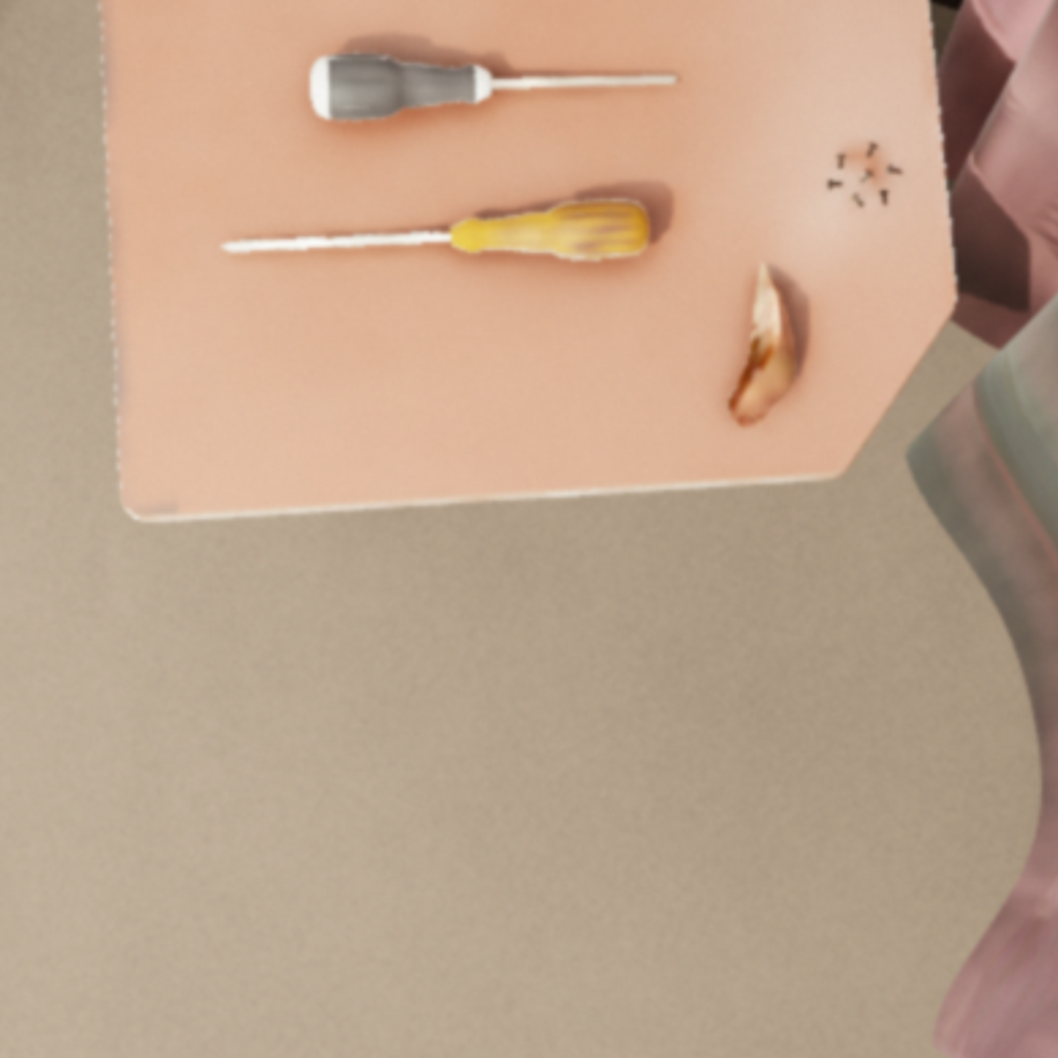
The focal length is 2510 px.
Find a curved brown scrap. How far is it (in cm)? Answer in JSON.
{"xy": [776, 368], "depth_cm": 127.0}
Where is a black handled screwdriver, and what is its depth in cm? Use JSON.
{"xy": [368, 80], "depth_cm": 127.7}
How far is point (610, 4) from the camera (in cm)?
131.9
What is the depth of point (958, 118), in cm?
151.5
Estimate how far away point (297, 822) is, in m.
1.711
